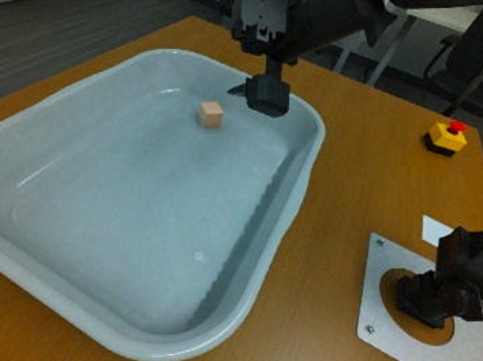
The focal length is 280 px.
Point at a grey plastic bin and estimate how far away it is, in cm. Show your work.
Pixel: (75, 210)
Opposite edges: (0, 121), (272, 257)
Span in pixels = √((272 - 0)² + (257 - 121)²) = 304 px
True span ≈ 47.0 cm
Depth = focal length · true span / span in pixels = 280 · 47.0 / 304 = 43.3 cm
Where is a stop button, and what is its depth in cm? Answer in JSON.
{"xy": [444, 138], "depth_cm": 76.6}
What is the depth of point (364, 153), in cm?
74.2
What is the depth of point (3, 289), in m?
0.382
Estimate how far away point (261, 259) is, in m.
0.366
